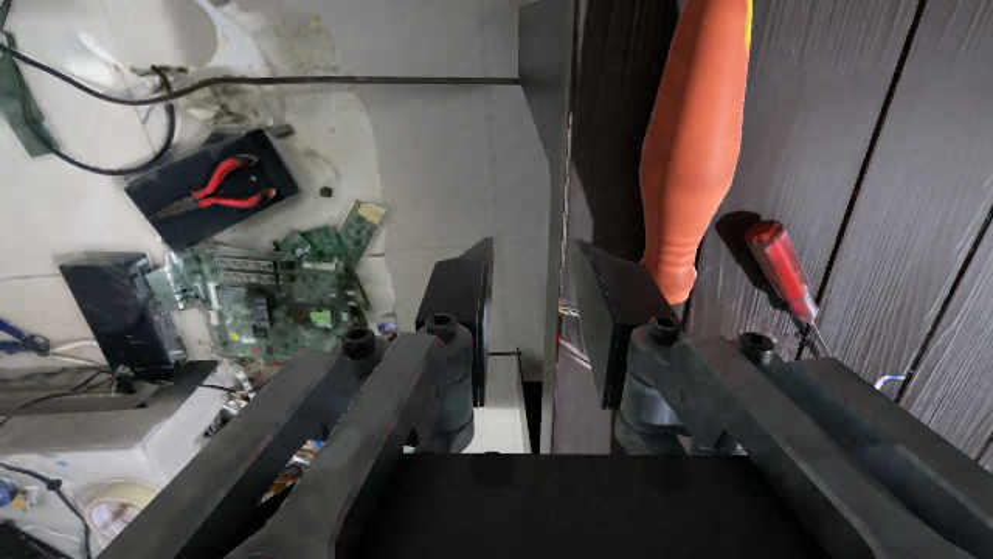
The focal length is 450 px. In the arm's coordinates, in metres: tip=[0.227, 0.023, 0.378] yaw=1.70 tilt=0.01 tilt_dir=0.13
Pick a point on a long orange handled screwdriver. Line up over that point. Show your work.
Long orange handled screwdriver: pixel (694, 90)
Going straight down, the gripper lands at: (516, 103)
Offset right in the image: about 0.048 m
Offset up in the image: about 0.044 m
Image right, in the arm's axes = (cos(yaw), sin(yaw)) = (cos(1.70), sin(1.70)) = (-0.129, 0.992)
Image up, in the arm's axes = (-sin(yaw), cos(yaw)) = (-0.992, -0.129)
Move = offset right * image right + offset up * image up = 0.048 * (-0.129, 0.992) + 0.044 * (-0.992, -0.129) = (-0.050, 0.042) m
New position = tip + move = (0.227, 0.023) + (-0.050, 0.042) = (0.177, 0.065) m
Length of the move = sqrt((-0.050)^2 + 0.042^2) = 0.065 m
Lined up to begin with (within 0.02 m)? 0.065 >= 0.02, so no
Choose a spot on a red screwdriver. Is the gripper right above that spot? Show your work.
Red screwdriver: pixel (770, 252)
Going straight down, the gripper lands at: (516, 103)
Offset right in the image: about 0.095 m
Offset up in the image: about -0.014 m
Image right, in the arm's axes = (cos(yaw), sin(yaw)) = (cos(1.70), sin(1.70)) = (-0.129, 0.992)
Image up, in the arm's axes = (-sin(yaw), cos(yaw)) = (-0.992, -0.129)
Move = offset right * image right + offset up * image up = 0.095 * (-0.129, 0.992) + (-0.014) * (-0.992, -0.129) = (0.002, 0.096) m
New position = tip + move = (0.227, 0.023) + (0.002, 0.096) = (0.229, 0.119) m
Length of the move = sqrt(0.002^2 + 0.096^2) = 0.096 m
Lined up (within 0.02 m)? 0.096 >= 0.02, so no
